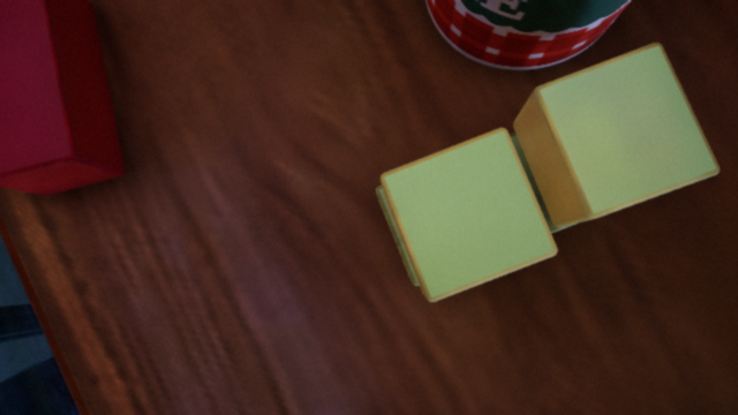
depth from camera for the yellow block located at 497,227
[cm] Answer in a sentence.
The distance from the camera to the yellow block located at 497,227 is 11.8cm.

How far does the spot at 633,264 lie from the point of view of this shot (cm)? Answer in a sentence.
The distance from the camera to the spot at 633,264 is 17.1cm.

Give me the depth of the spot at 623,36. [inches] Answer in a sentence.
Relative to the camera, the spot at 623,36 sits at a depth of 7.0in.

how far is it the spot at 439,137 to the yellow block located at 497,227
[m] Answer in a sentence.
The straight-line distance between the spot at 439,137 and the yellow block located at 497,227 is 0.067m.

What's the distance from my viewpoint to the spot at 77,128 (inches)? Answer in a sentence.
The distance from the camera to the spot at 77,128 is 6.3in.

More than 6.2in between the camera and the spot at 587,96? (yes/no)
No.

